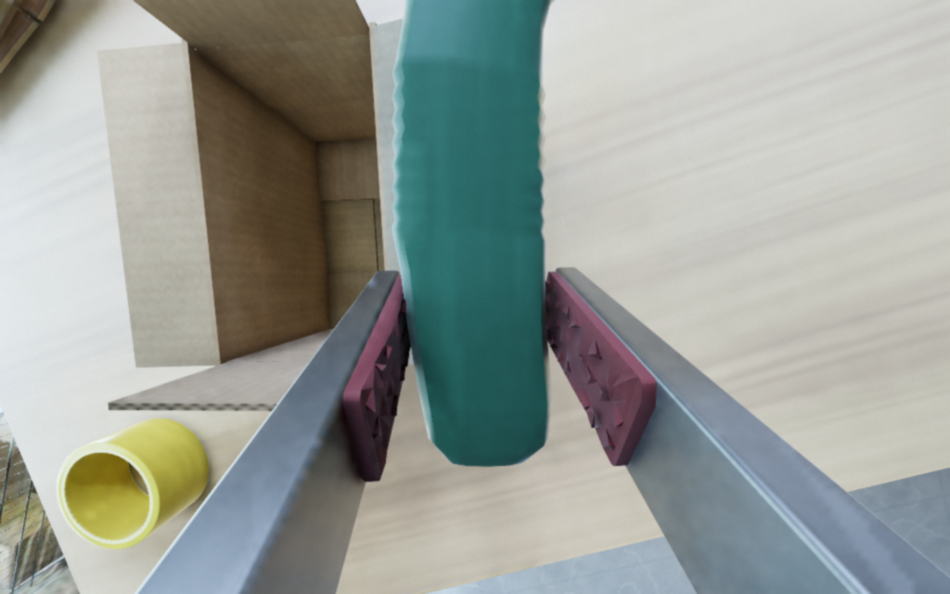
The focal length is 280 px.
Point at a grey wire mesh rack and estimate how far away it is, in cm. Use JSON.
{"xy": [54, 574], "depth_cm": 70.4}
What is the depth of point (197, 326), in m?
0.147
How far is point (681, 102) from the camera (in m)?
0.222
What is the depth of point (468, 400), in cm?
6.0
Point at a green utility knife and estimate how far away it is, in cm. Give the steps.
Pixel: (489, 95)
Endpoints: (392, 232), (543, 233)
Apparent size = sqrt((543 - 392)^2 + (233 - 232)^2) = 151 px
Real size ≈ 3.0 cm
Depth = focal length * real size / apparent size = 280 * 3.0 / 151 = 5.6 cm
